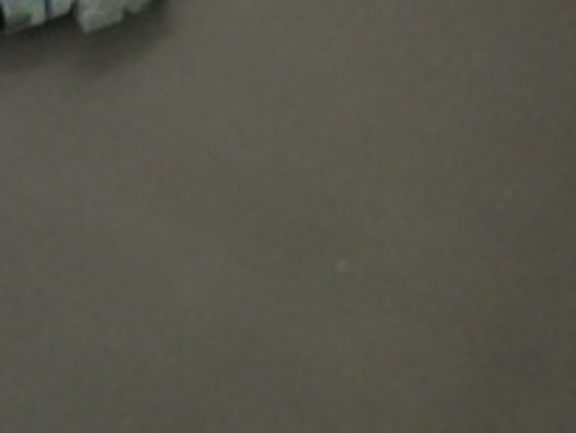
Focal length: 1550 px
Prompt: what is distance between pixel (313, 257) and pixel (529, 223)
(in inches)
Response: 3.1

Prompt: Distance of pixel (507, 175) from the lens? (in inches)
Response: 21.2

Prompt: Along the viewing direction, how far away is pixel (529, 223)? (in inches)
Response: 21.0

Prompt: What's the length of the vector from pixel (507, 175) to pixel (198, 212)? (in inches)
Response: 4.3

